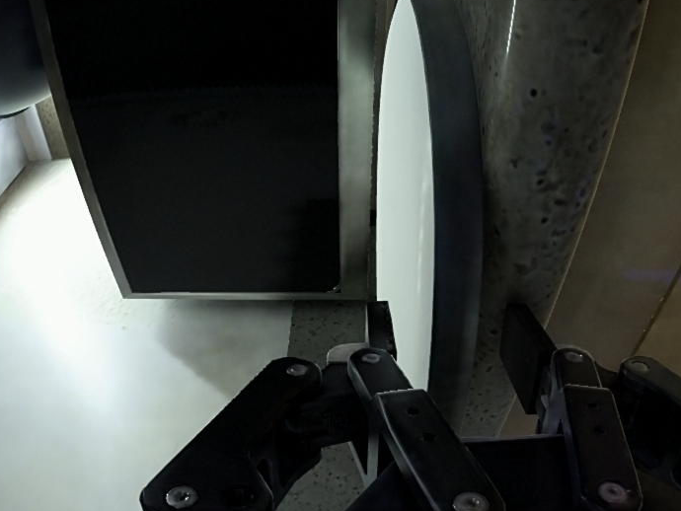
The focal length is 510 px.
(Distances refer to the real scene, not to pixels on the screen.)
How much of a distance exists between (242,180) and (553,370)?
321mm

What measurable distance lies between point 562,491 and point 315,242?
0.369 metres

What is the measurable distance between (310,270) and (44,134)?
2.082 feet

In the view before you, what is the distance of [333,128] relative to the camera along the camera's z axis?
14.49 inches

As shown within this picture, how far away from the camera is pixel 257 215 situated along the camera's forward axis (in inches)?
16.59

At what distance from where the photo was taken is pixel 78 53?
324 millimetres

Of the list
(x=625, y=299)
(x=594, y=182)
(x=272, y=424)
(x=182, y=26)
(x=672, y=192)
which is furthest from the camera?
(x=182, y=26)

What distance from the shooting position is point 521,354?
0.481ft

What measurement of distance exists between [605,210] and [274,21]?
9.53 inches

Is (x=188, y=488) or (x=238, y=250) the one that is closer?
(x=188, y=488)

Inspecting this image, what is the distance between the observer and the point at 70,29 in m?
0.311

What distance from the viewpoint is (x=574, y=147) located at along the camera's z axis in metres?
0.127

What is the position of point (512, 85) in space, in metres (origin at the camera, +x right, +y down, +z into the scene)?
(0.045, -0.045, 0.124)

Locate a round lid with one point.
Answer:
(424, 102)

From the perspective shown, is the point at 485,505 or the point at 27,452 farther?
the point at 27,452

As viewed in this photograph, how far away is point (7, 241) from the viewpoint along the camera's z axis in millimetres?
640

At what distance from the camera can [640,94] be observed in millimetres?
150

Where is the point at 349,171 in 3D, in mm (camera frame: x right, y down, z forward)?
(7, -66, 394)
